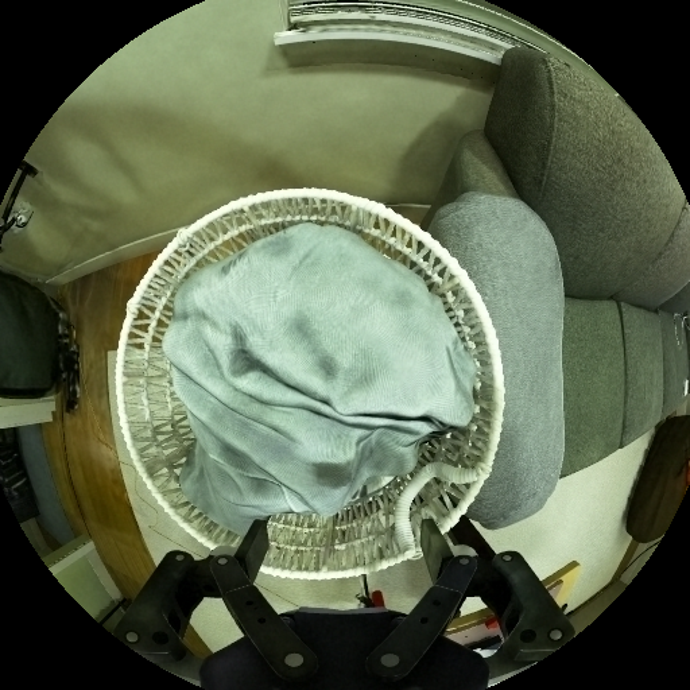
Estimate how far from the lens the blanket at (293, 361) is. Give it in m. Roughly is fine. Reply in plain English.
The estimated depth of the blanket at (293, 361) from the camera is 0.23 meters.

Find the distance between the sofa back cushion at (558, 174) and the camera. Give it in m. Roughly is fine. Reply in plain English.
The sofa back cushion at (558, 174) is at a depth of 0.26 meters.

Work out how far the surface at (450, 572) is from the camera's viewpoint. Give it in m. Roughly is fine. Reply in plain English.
The depth of the surface at (450, 572) is 0.07 meters.

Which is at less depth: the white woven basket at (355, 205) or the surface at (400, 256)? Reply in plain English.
Between the white woven basket at (355, 205) and the surface at (400, 256), the one closer to the camera is the white woven basket at (355, 205).

